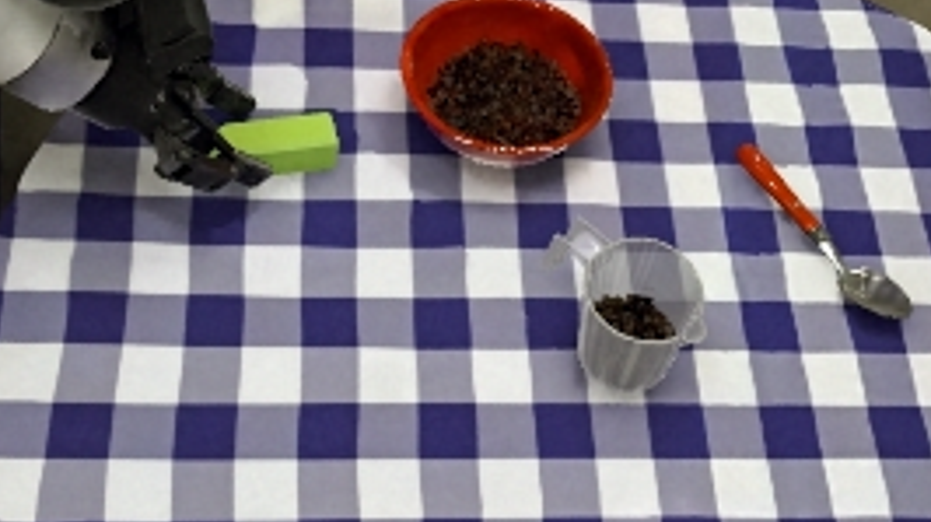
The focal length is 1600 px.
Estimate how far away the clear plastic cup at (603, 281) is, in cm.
108.6
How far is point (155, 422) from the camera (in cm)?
106.7
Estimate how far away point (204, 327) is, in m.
1.116
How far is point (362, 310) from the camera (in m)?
1.141
